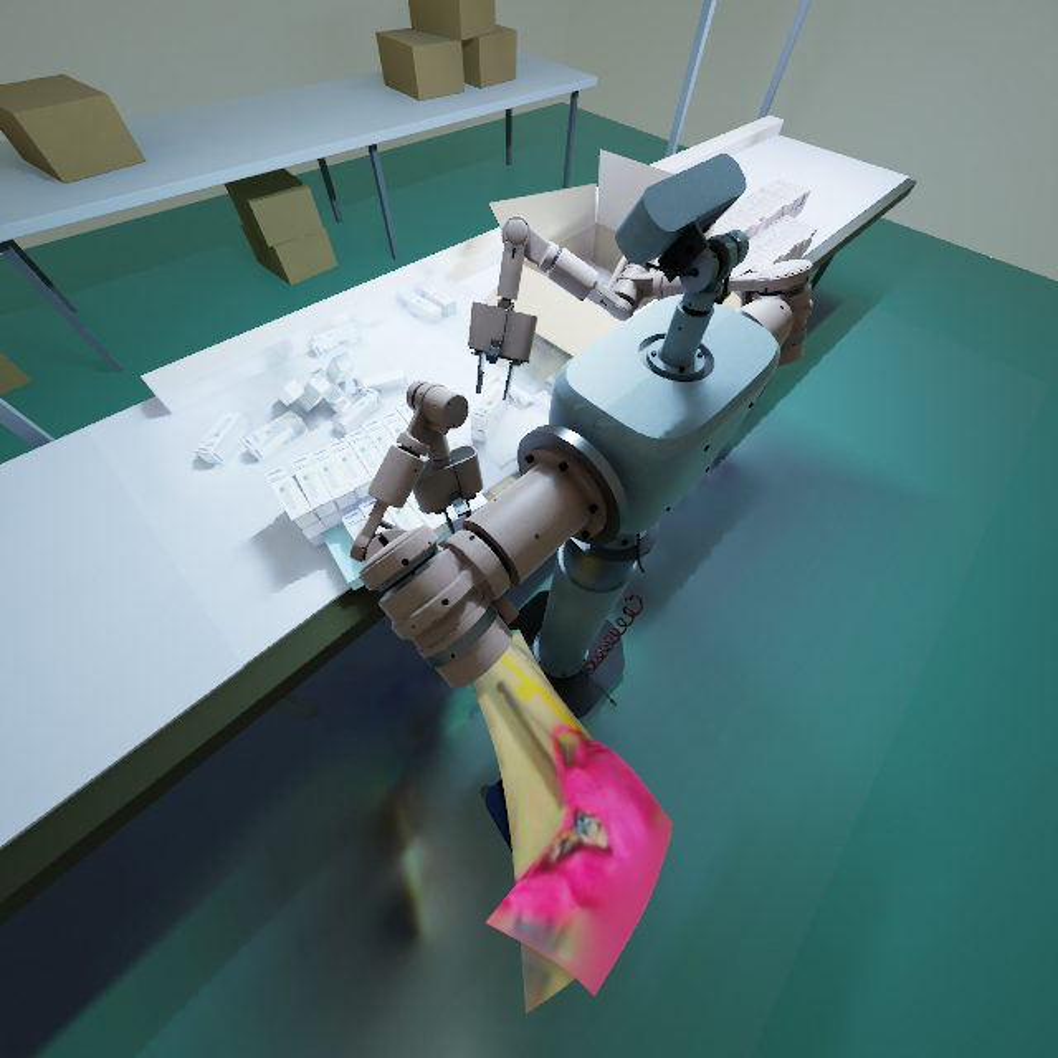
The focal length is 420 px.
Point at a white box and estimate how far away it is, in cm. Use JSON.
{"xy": [217, 450], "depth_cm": 110.4}
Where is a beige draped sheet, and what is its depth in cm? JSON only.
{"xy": [534, 766], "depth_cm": 97.0}
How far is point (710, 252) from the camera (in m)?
0.38
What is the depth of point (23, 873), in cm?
68.2
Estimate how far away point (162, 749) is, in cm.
78.1
